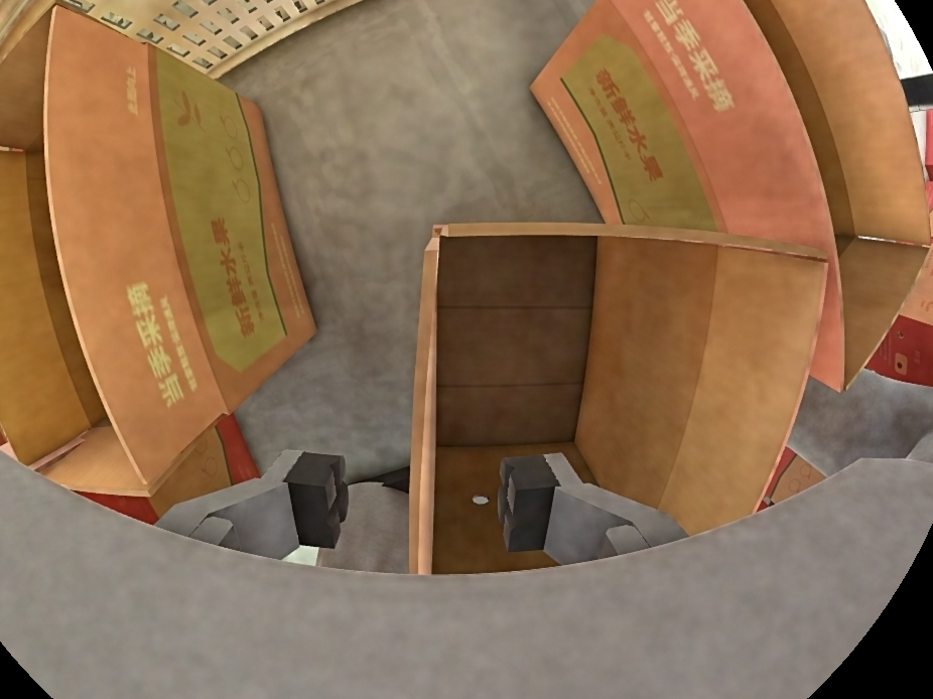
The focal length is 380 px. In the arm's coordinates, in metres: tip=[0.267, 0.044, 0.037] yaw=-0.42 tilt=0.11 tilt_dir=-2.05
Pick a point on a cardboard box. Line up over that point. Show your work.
Cardboard box: pixel (136, 189)
Spot straight below the gripper: (428, 386)
Error right in the picture ≈ -0.163 m
Error up in the picture ≈ 0.088 m
Picture right, in the arm's axes = (cos(yaw), sin(yaw)) = (cos(-0.42), sin(-0.42)) = (0.913, -0.408)
Picture up, in the arm's axes = (-sin(yaw), cos(yaw)) = (0.408, 0.913)
Move = error right × picture right + error up × picture up = -0.163 × (0.913, -0.408) + 0.088 × (0.408, 0.913) = (-0.113, 0.147) m
New position = tip + move = (0.267, 0.044) + (-0.113, 0.147) = (0.154, 0.191) m
Distance to move = √((-0.113)² + 0.147²) = 0.185 m
Lined up already (within 0.02 m)? 0.185 ≥ 0.02, so no
